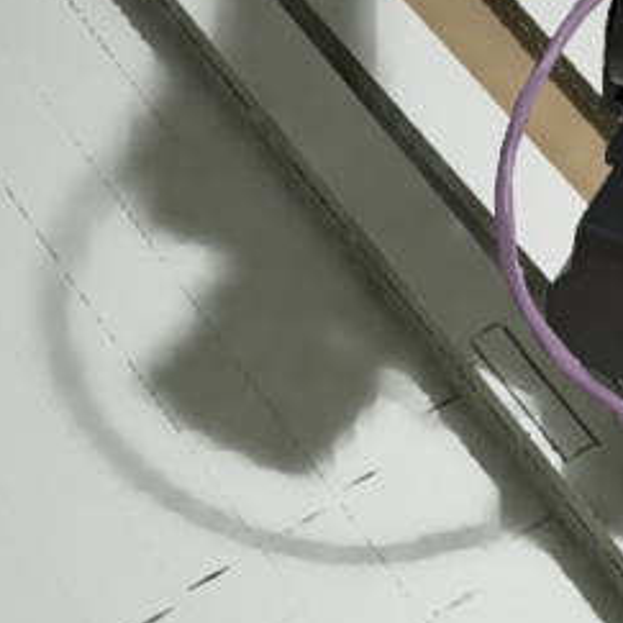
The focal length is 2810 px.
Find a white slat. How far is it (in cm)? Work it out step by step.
Position in the image: (239, 614)
Edges: (150, 551), (225, 497)
Size in the image = sqrt((225 - 150)^2 + (551 - 497)^2) = 92 px
Physical size: about 4.2 cm
Depth = focal length * physical size / size in the image = 2810 * 4.2 / 92 = 128.3 cm
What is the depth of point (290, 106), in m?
1.393
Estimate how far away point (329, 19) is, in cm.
144.1
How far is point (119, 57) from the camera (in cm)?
146.2
